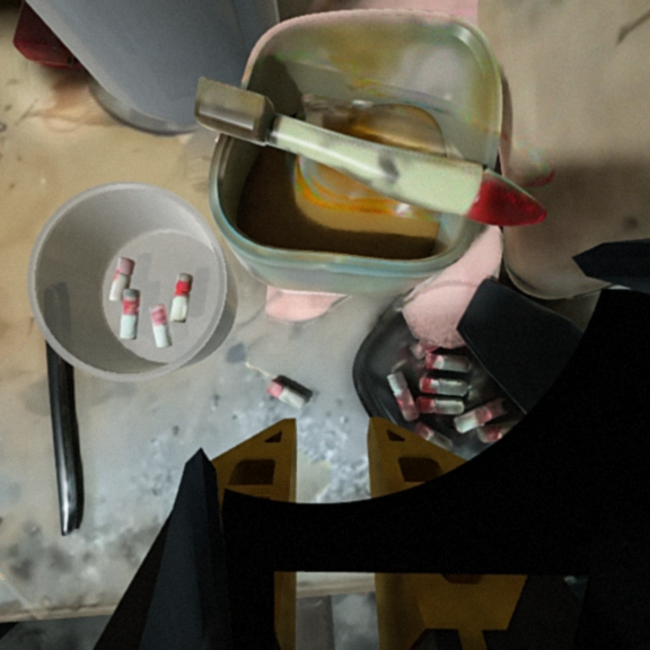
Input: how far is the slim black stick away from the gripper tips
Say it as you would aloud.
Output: One hundred seventy millimetres.
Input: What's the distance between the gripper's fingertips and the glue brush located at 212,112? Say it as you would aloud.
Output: One hundred seventeen millimetres.
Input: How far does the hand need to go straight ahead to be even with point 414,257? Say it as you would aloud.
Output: Eighty-nine millimetres.
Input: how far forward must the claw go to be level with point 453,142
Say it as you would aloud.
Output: One hundred twenty-three millimetres.
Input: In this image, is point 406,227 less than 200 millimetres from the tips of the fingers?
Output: Yes.
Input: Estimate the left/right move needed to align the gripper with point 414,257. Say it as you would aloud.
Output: Right: forty-six millimetres.
